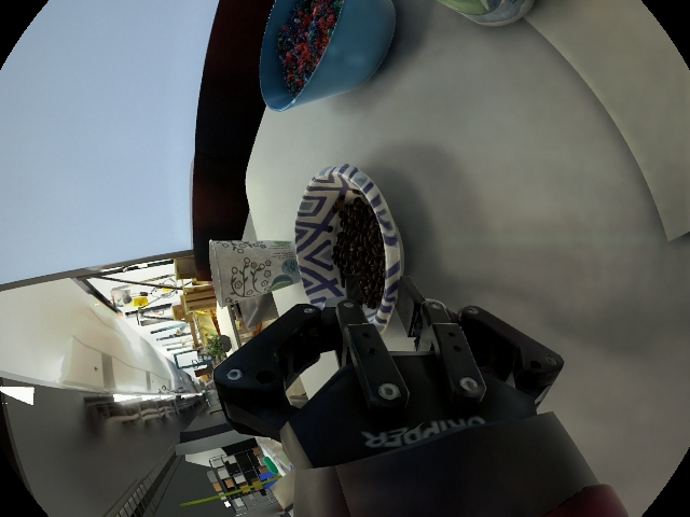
Is the paper cup at (252,278) farther from the camera than the blue bowl at (356,24), or is it the other way around? Answer: The paper cup.
For my depth test, please say which of the coffee bean at (356,252) and the spot at (472,297) is the farther object. Answer: The coffee bean at (356,252) is farther.
What distance is the spot at (477,419) from the camera at in meters? No need to be exact. Answer: 0.06 meters from the camera.
Work out how far the spot at (303,82) is from the camera's viewpoint. Report lengths in meters. No need to be exact. Answer: It's roughly 0.21 meters from the lens.
Along the viewing direction, how far away is the spot at (225,103) in meters? No need to be exact. Answer: I'd estimate 0.84 meters.
How far is the spot at (432,252) from me, looking through this camera in meters? No need to be exact. Answer: About 0.18 meters.
What distance is the spot at (583,347) from the camera at in meters? No need to be exact. Answer: Maybe 0.10 meters.
